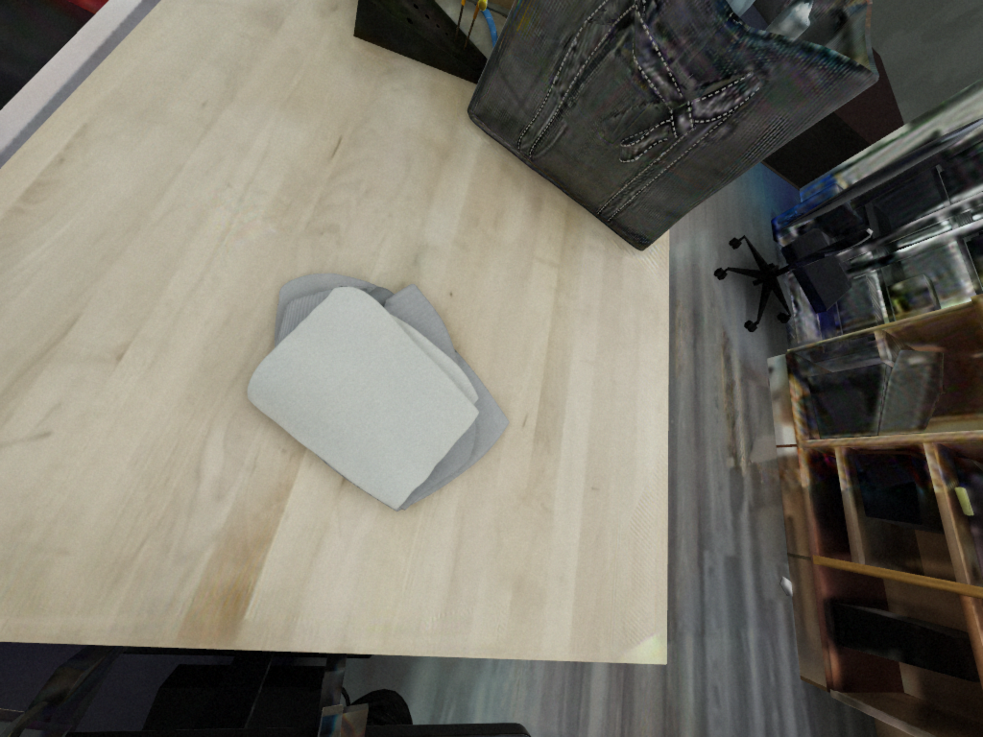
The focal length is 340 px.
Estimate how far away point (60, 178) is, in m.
0.319
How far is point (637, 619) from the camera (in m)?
0.432
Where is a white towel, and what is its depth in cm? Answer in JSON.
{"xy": [385, 416], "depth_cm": 33.0}
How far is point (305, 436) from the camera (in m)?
0.322
